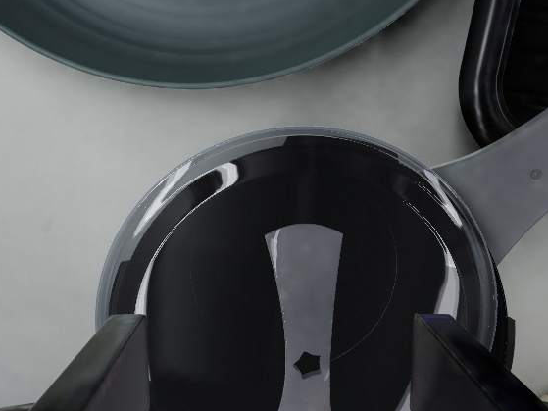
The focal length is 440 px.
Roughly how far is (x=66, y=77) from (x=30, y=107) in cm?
2.2

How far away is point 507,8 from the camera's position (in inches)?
6.37

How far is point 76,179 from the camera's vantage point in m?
0.200

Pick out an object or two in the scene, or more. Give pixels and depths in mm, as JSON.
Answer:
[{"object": "black pot", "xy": [499, 192], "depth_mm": 129}]

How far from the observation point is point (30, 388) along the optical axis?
21.3 cm

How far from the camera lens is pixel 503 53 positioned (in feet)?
0.539

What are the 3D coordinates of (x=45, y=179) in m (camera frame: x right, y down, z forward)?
(-0.106, -0.012, 0.200)

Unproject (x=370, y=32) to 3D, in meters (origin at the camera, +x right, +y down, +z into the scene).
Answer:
(0.034, -0.062, 0.157)

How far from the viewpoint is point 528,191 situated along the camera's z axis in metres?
0.129

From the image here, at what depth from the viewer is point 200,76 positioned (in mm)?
167

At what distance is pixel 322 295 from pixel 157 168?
0.121 meters

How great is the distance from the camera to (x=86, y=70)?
6.17 inches

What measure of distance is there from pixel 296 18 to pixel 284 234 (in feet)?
0.367

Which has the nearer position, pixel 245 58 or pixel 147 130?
pixel 245 58

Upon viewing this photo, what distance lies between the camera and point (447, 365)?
0.072 meters

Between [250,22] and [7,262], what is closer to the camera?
[250,22]

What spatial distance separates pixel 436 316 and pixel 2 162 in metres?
0.198
